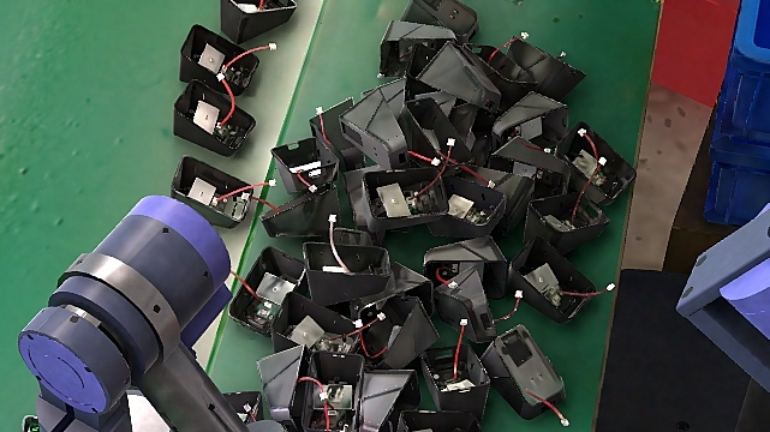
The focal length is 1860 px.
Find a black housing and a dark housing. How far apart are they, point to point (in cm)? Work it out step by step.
Black housing: pixel (208, 118), depth ≈ 156.7 cm
Dark housing: pixel (374, 423), depth ≈ 134.3 cm
Offset across the image ≈ 28.1 cm
Depth offset = 156.7 - 134.3 = 22.4 cm
Straight-line distance = √(offset across the image² + depth offset²) = √(28.1² + 22.4²) = 35.9 cm
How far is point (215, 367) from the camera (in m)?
1.423
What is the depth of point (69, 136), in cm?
158.0
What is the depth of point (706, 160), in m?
2.045
